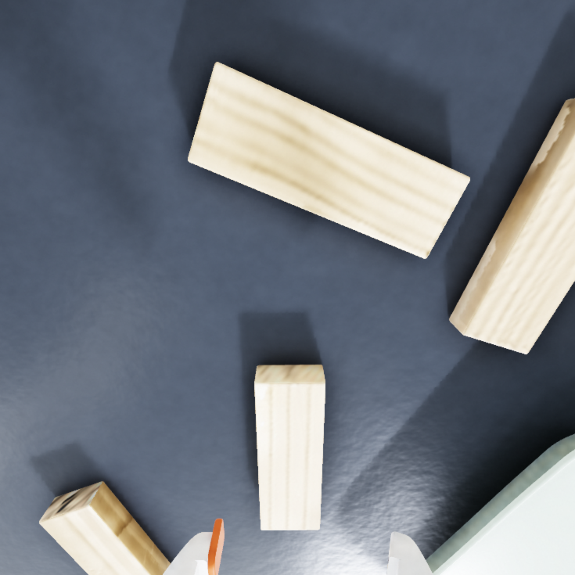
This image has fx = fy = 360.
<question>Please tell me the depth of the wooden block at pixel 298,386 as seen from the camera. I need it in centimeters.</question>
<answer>10.8 centimeters</answer>
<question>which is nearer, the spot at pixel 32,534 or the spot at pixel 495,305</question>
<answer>the spot at pixel 495,305</answer>
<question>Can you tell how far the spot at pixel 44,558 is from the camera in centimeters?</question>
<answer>15.0 centimeters</answer>
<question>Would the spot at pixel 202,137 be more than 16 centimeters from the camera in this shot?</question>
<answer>nope</answer>
